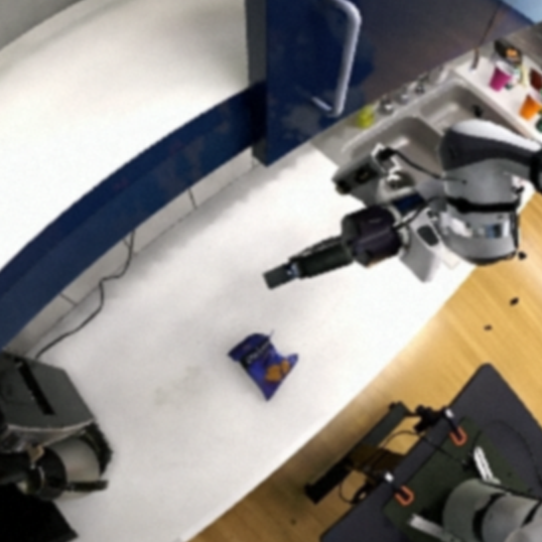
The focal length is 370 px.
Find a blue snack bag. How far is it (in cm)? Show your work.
Pixel: (259, 364)
Edges: (247, 337), (283, 379)
Size in the image = sqrt((283 - 247)^2 + (379 - 337)^2) = 55 px
Physical size ≈ 11.8 cm
Depth = focal length * physical size / size in the image = 370 * 11.8 / 55 = 79.4 cm
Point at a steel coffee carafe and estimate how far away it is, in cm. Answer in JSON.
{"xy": [72, 457], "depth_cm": 67.6}
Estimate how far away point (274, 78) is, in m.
0.219
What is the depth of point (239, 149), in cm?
30.7
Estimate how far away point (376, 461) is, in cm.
115.5
